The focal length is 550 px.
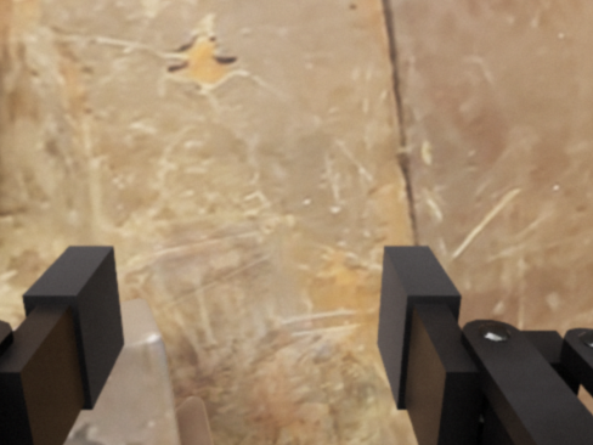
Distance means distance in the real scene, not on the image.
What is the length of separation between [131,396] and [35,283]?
9.3 centimetres

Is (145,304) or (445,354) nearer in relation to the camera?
(445,354)

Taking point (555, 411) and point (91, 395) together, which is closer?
point (555, 411)

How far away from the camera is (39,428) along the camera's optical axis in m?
0.061

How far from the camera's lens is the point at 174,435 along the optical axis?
0.160 m

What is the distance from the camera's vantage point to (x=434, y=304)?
2.80 inches

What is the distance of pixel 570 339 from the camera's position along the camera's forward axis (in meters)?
0.061

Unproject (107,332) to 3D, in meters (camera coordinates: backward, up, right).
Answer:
(-0.082, -0.017, -0.028)

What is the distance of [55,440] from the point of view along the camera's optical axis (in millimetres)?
65

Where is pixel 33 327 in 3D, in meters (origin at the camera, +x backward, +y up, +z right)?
(-0.064, -0.012, -0.031)

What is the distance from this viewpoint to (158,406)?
0.517 feet

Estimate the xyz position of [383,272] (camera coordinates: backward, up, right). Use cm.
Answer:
(-8.7, -0.8, 1.4)

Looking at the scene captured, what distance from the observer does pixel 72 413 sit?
7.0 cm

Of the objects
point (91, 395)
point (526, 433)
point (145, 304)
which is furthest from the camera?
point (145, 304)

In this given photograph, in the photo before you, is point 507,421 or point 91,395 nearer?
point 507,421

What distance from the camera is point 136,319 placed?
6.77 inches

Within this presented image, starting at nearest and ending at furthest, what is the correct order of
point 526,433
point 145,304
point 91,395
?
point 526,433, point 91,395, point 145,304

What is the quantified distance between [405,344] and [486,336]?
1.5 centimetres

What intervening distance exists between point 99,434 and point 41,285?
0.098 m

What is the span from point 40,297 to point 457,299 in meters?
0.053

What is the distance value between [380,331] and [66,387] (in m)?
0.047

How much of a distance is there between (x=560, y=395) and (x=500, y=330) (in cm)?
1.1

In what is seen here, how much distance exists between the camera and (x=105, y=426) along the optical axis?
0.153 meters
